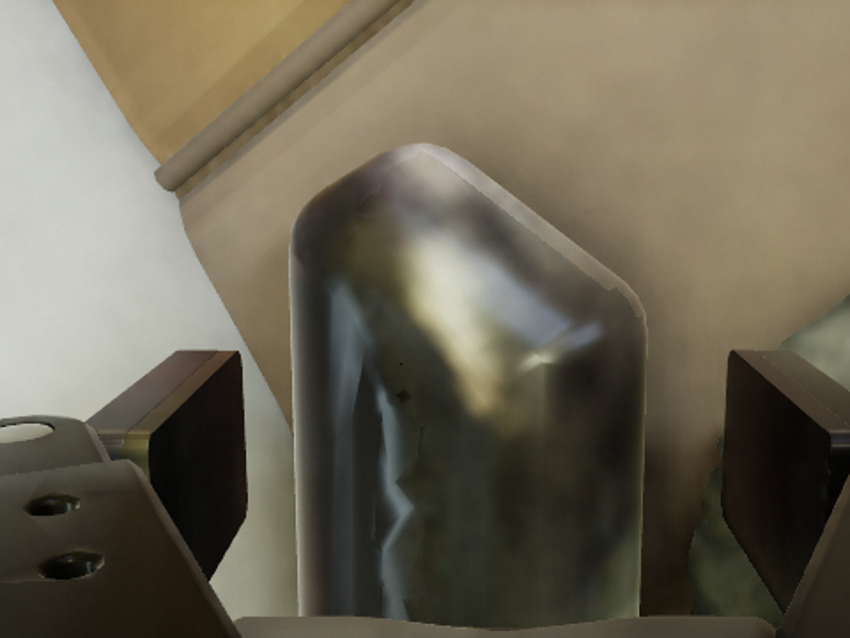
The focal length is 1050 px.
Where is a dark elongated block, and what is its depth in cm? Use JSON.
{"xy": [487, 353], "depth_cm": 13.5}
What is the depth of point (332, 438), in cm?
14.6
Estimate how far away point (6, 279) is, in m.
0.186
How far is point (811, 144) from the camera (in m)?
0.154
